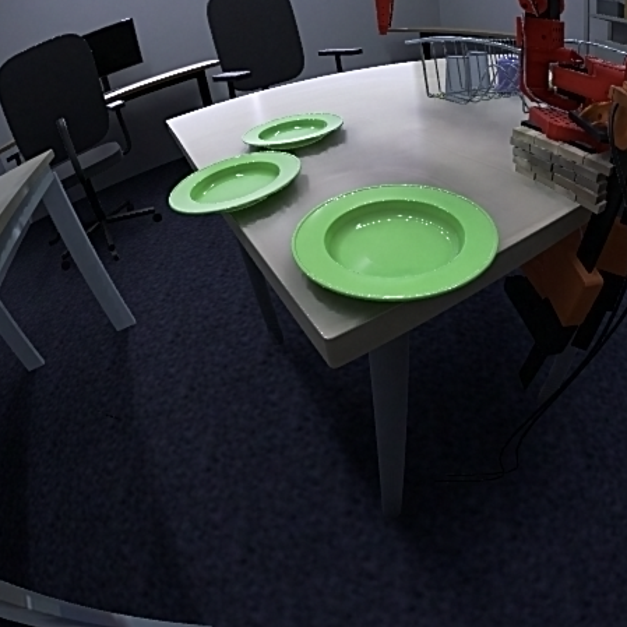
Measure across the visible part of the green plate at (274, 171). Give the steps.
Actual size ≈ 12.5 cm
Edge pixels: (169, 205), (300, 161)
Size in the image = √((300 - 169)² + (205 - 161)²) = 138 px
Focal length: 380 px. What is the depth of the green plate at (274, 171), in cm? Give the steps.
Distance = focal length · actual size / size in the image = 380 · 12.5 / 138 = 34.4 cm
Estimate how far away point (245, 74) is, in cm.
130.2
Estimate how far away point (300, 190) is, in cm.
32.8
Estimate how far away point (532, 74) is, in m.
0.284
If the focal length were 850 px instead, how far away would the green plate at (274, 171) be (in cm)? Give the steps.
Distance = focal length · actual size / size in the image = 850 · 12.5 / 138 = 77.0 cm
